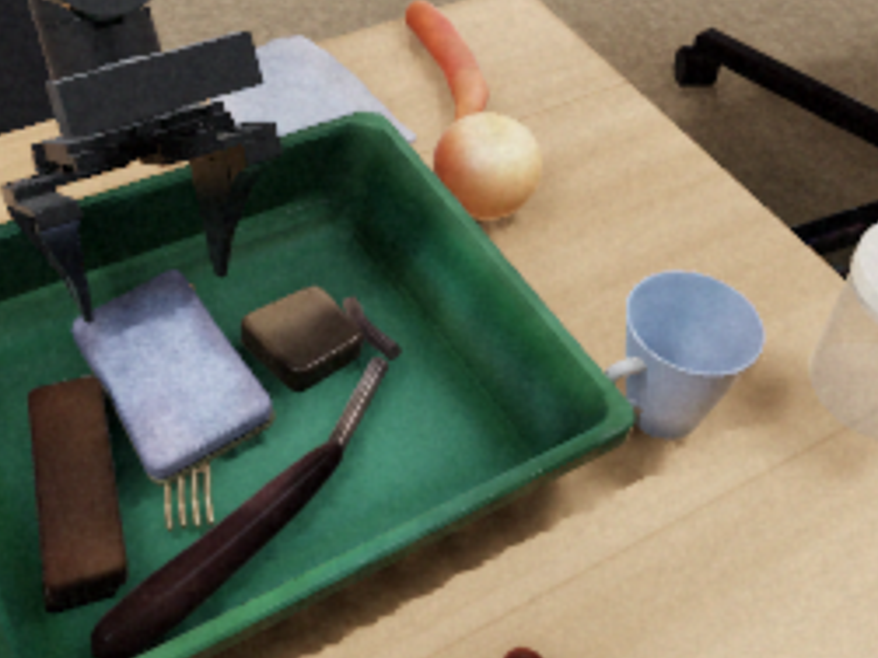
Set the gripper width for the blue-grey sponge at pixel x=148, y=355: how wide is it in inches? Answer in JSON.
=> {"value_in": 2.7}
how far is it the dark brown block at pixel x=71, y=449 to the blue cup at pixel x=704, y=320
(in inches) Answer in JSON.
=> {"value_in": 13.7}
